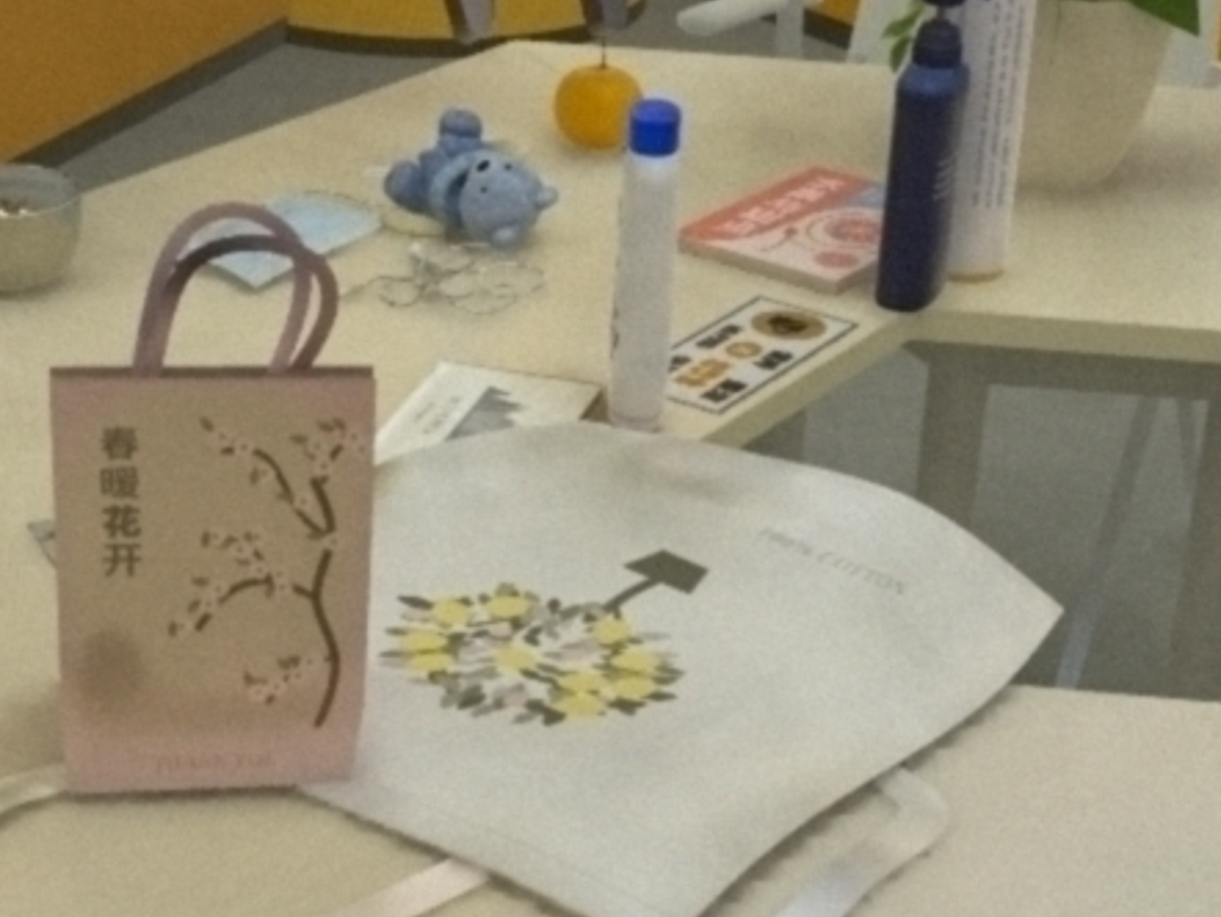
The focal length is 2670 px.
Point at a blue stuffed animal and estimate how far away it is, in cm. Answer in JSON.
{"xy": [454, 180], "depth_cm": 199.7}
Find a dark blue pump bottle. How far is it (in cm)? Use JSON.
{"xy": [924, 194], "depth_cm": 187.6}
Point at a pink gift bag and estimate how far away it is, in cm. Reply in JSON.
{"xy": [252, 586], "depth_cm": 127.2}
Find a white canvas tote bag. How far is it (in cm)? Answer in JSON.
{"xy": [633, 611], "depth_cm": 147.2}
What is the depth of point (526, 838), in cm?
125.6
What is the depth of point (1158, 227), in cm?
211.1
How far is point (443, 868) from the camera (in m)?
1.241
